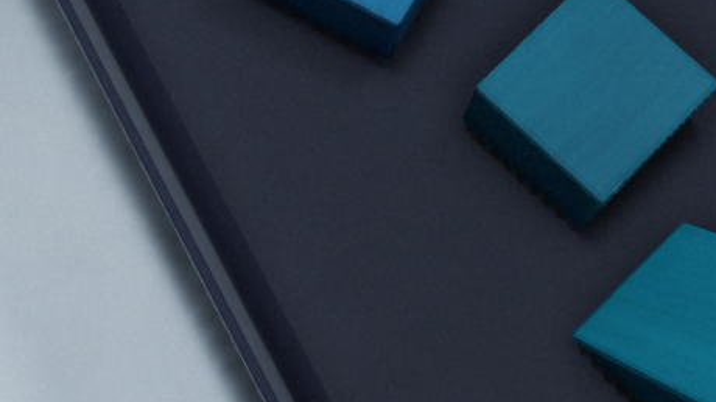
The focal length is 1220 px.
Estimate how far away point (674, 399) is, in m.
0.18
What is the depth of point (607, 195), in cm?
19.1
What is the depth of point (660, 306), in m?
0.19
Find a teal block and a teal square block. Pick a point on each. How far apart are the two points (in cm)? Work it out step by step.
Teal block: pixel (691, 329), depth ~ 18.8 cm
Teal square block: pixel (568, 75), depth ~ 19.5 cm
Offset across the image ~ 4.4 cm
Depth offset = 19.5 - 18.8 = 0.7 cm
Distance = sqrt(offset across the image**2 + depth offset**2) = sqrt(4.4**2 + 0.7**2) = 4.5 cm
